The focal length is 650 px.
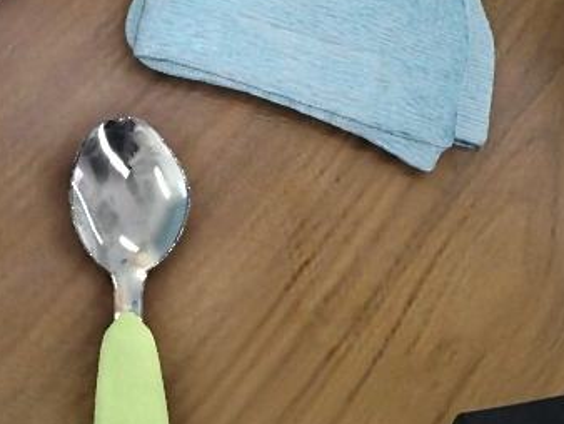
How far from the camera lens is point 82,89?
19.0 cm

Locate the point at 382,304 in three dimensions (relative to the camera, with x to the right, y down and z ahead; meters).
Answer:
(0.031, 0.028, 0.196)

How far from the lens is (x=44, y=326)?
169 millimetres

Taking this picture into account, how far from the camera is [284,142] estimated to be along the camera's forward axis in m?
0.202

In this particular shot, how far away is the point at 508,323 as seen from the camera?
0.206 meters

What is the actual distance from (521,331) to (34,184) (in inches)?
6.34

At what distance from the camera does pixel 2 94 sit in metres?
0.183

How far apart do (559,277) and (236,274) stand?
0.115 metres

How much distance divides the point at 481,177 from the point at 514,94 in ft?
0.127

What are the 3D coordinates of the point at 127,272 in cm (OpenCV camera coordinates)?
(-4.2, 1.7, 17.4)

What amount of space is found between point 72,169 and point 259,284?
0.064 meters

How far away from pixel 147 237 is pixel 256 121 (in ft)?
0.167

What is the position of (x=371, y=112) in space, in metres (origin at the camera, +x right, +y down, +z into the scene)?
(0.028, -0.031, 0.204)

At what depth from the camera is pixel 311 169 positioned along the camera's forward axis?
0.202m

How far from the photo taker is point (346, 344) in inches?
7.49

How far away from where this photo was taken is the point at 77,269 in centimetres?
17.6

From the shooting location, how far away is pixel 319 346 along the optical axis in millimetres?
188
